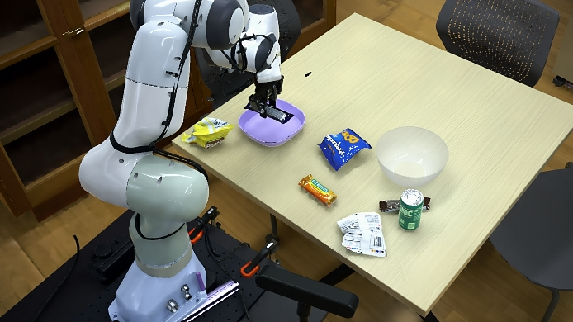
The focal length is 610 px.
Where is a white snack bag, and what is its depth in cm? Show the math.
Position in the image: (369, 231)
Edges: (343, 239), (382, 233)
Size in pixels = sqrt((382 - 343)^2 + (239 - 233)^2) = 39 px
Real size: about 10.0 cm
Depth = focal length * real size / size in pixels = 610 * 10.0 / 39 = 156.4 cm
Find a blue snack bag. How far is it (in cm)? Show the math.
Position in the image: (347, 146)
Edges: (326, 156), (358, 135)
Size in pixels = sqrt((358 - 326)^2 + (156 - 135)^2) = 38 px
Real size: about 11.6 cm
Depth = focal length * real size / size in pixels = 610 * 11.6 / 38 = 186.2 cm
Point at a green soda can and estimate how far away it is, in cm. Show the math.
Position in the image: (410, 220)
Edges: (407, 230), (413, 189)
Size in pixels = sqrt((413 - 407)^2 + (230 - 189)^2) = 41 px
Real size: about 11.0 cm
Depth = focal length * real size / size in pixels = 610 * 11.0 / 41 = 163.7 cm
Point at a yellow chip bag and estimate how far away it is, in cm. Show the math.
Position in the image: (207, 130)
Edges: (203, 146), (213, 118)
Size in pixels = sqrt((213 - 203)^2 + (146 - 118)^2) = 30 px
Real size: about 8.9 cm
Depth = focal length * real size / size in pixels = 610 * 8.9 / 30 = 181.0 cm
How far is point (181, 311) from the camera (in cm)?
131.9
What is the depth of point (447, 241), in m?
1.561
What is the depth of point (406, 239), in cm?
156.7
